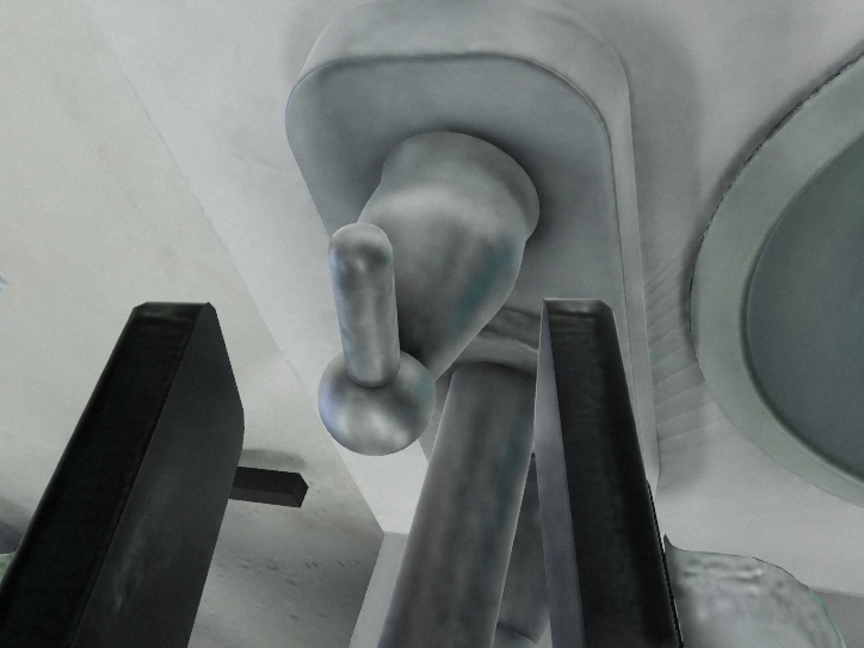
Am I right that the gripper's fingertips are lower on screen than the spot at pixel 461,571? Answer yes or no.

No.

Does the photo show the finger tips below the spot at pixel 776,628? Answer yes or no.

No.

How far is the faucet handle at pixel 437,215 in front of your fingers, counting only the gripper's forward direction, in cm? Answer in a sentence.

Moving straight along its axis, the tool tip reaches the level of the faucet handle at pixel 437,215 after 3.9cm.

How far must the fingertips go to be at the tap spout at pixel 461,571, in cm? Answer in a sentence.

Measured at the fingertips, my distance to the tap spout at pixel 461,571 is 6.8cm.

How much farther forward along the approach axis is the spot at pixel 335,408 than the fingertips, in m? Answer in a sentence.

Only counting the approach direction, the spot at pixel 335,408 is forward of the fingertip plane by 0.012m.

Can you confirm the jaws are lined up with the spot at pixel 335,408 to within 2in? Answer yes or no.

yes

